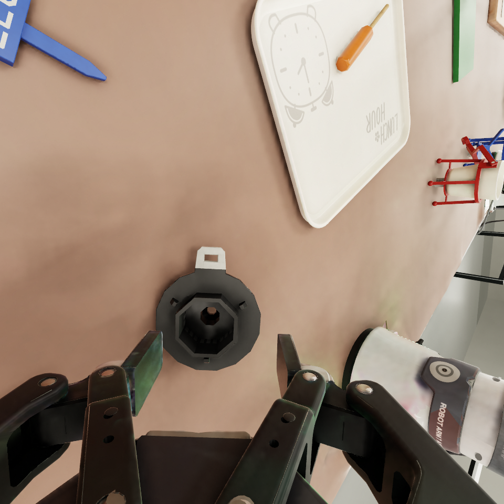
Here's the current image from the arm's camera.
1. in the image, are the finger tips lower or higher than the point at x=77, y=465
higher
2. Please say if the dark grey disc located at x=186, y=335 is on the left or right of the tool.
left
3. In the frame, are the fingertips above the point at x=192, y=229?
no
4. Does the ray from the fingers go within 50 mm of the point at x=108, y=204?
no
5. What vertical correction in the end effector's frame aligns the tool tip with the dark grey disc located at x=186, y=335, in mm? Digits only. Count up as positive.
-22
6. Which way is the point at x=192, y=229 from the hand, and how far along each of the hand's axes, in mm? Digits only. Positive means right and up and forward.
-29, +55, +86
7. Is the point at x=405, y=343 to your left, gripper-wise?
no
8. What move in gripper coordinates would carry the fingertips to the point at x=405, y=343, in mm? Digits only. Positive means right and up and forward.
+267, -145, +273
